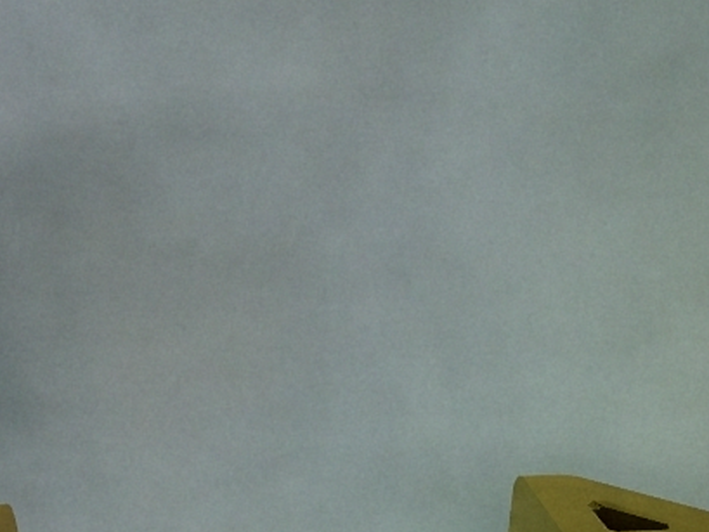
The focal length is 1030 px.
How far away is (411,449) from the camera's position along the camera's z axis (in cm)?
13.0

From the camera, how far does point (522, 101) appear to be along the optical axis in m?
0.11

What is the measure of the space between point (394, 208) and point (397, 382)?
24 mm

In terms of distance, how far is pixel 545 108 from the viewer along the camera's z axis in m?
0.11

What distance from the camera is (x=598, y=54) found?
105 millimetres

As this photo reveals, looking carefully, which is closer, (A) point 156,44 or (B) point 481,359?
(A) point 156,44

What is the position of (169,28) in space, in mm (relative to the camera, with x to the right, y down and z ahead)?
(-18, -23, 98)

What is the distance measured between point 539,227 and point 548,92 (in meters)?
0.02

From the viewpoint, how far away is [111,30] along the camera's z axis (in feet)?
0.32

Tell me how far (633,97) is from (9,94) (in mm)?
63

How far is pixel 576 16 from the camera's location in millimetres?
102

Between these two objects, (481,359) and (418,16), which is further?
(481,359)

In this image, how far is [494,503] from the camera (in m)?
0.14

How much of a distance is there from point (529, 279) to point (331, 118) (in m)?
0.03

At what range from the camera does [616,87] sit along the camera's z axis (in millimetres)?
107

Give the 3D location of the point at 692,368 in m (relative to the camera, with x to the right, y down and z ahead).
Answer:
(0.040, 0.012, 0.128)

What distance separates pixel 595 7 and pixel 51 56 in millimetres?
53

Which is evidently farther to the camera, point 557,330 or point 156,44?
point 557,330

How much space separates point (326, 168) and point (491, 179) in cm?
1.8

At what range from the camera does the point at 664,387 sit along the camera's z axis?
12.9cm

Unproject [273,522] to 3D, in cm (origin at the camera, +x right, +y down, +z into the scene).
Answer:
(-1.1, 3.4, 13.5)
